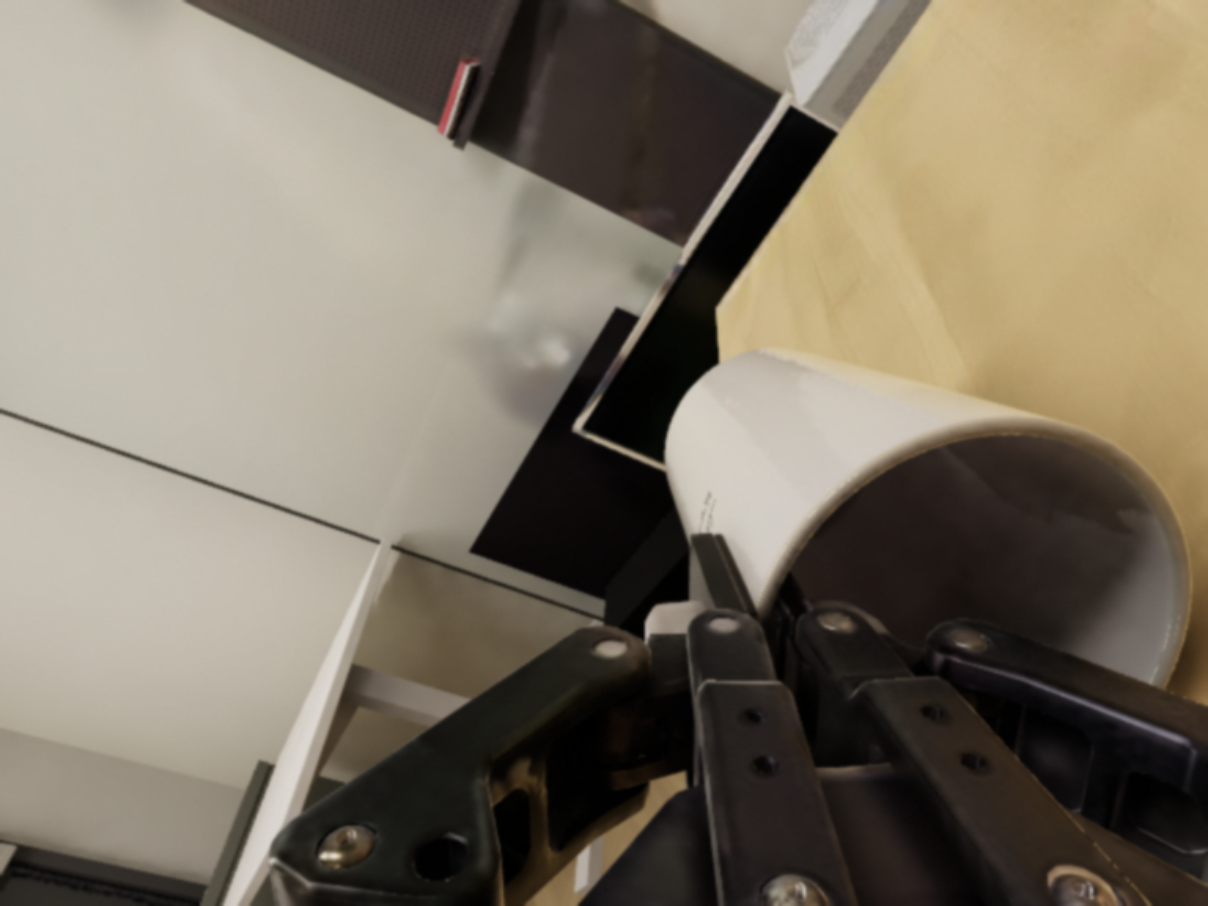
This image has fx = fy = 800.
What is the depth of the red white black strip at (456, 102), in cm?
127.2
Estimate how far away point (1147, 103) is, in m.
0.229
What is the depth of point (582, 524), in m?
2.064
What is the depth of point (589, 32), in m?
1.269
